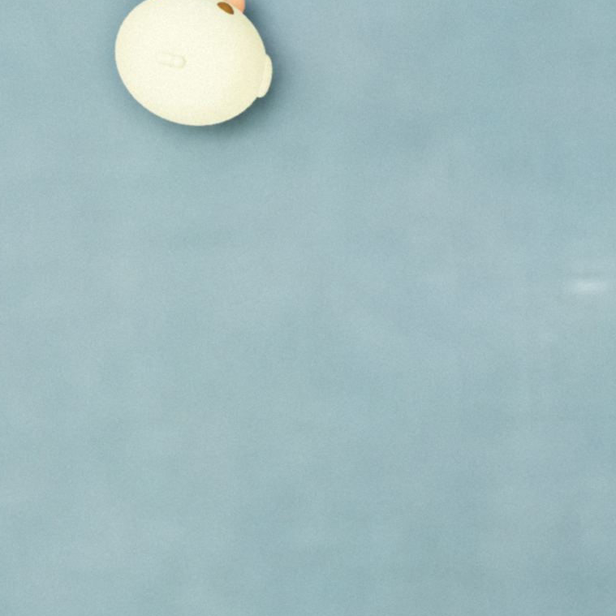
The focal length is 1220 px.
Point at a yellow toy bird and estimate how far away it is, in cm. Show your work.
Pixel: (178, 35)
Endpoints: (122, 81), (253, 26)
Size in pixels = √((253 - 122)² + (81 - 26)²) = 142 px
Actual size ≈ 3.2 cm
Distance = focal length · actual size / size in pixels = 1220 · 3.2 / 142 = 27.5 cm
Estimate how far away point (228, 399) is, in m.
0.316
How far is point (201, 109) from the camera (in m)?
0.277
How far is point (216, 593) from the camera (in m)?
0.324
